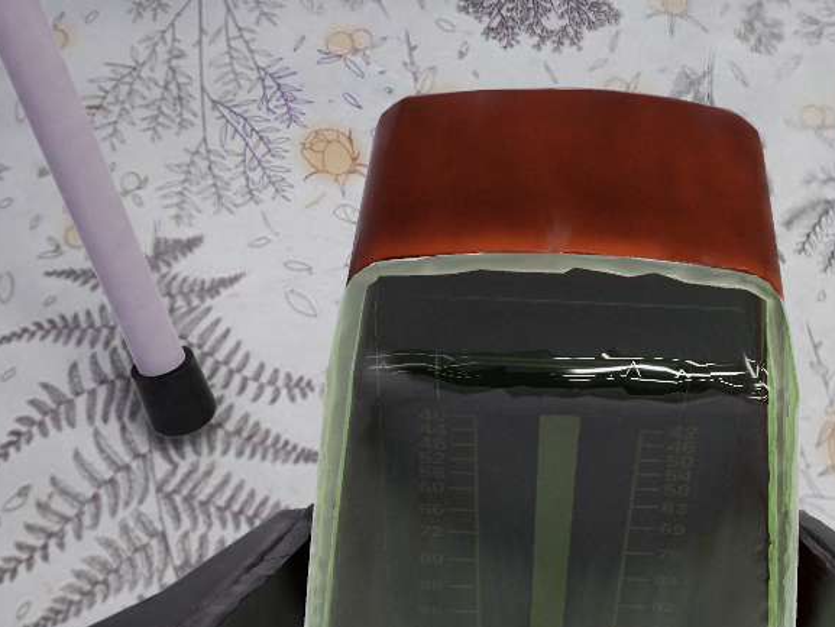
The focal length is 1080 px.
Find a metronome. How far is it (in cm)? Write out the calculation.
Position in the image: (424, 204)
Opposite edges: (365, 183), (769, 196)
Size in pixels = sqrt((769 - 365)**2 + (196 - 183)**2) = 404 px
Physical size ~ 3.8 cm
Distance = focal length * physical size / size in pixels = 1080 * 3.8 / 404 = 10.2 cm
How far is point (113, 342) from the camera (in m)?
0.334
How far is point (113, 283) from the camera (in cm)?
28.6
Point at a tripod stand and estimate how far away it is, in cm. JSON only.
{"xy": [65, 152], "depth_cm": 26.5}
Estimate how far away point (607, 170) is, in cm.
9.9
